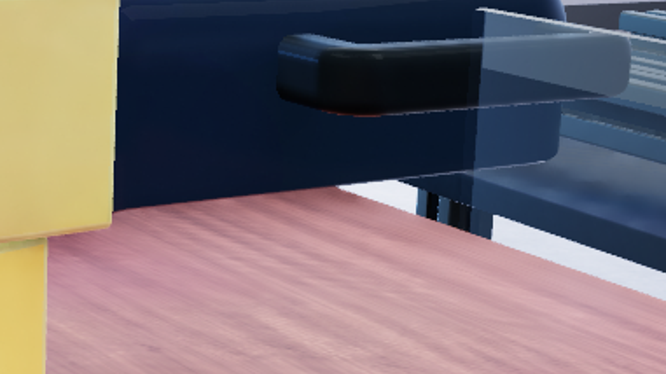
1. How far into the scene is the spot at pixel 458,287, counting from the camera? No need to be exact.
30 cm.
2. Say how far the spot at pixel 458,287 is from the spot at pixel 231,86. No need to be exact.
8 cm.
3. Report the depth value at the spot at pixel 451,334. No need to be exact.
27 cm.
